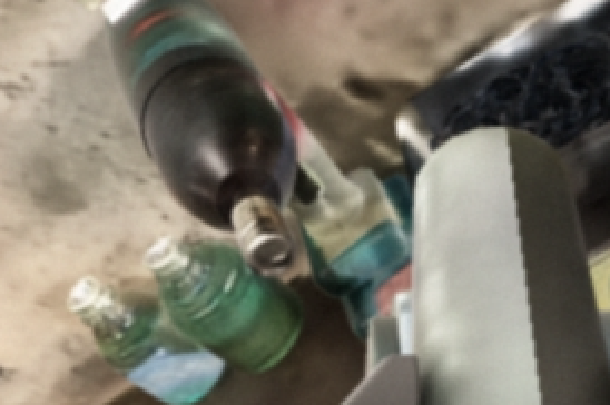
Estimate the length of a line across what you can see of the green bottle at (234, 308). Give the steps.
Real size ≈ 10.8 cm
Edges: (149, 244), (289, 350)
Apparent size = √((289 - 149)² + (350 - 244)²) = 176 px
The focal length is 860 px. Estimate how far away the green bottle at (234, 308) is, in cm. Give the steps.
Distance from the camera = focal length · real size / apparent size = 860 · 10.8 / 176 = 52.8 cm
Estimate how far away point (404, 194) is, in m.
0.52
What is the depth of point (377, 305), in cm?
48.7
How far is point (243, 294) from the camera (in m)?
0.52
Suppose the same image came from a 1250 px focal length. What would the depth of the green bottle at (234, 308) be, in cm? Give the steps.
Distance from the camera = focal length · real size / apparent size = 1250 · 10.8 / 176 = 76.7 cm
